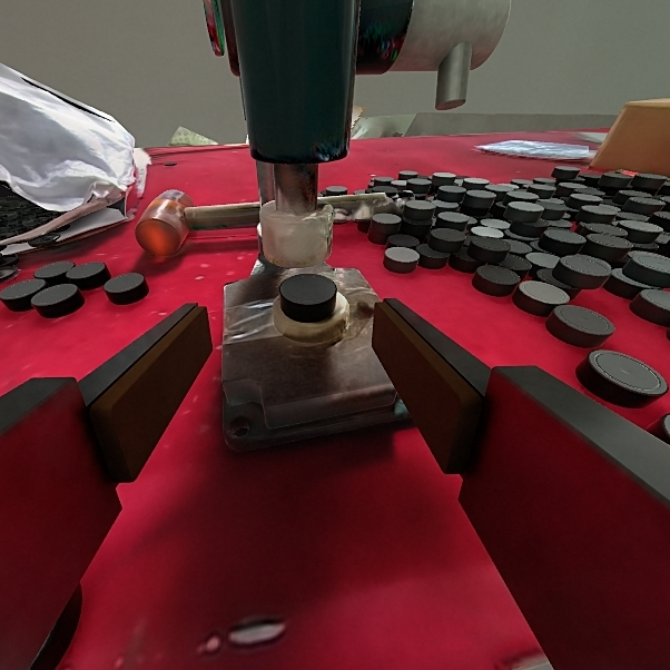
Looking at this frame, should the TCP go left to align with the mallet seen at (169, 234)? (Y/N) Y.
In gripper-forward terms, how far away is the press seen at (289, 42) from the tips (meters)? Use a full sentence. Along the gripper's pointing direction, the press seen at (289, 42) lies ahead of the fingertips by 0.032 m.
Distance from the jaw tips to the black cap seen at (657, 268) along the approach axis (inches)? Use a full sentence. In the gripper's forward direction, the gap from the tips to the black cap seen at (657, 268) measures 5.6 in.
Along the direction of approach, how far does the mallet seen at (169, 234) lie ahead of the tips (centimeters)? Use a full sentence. Measured along the approach axis, the fingertips are short of the mallet seen at (169, 234) by 23.4 cm.
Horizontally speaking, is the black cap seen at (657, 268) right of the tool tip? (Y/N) Y.
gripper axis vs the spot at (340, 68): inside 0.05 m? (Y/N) N.
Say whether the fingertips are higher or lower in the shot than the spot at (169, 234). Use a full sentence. In the shot, the fingertips appear lower than the spot at (169, 234).
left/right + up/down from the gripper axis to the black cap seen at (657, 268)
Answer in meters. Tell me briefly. Go 0.299 m to the right and 0.010 m down.
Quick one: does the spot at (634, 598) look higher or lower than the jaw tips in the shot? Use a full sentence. The spot at (634, 598) is lower in the shot.
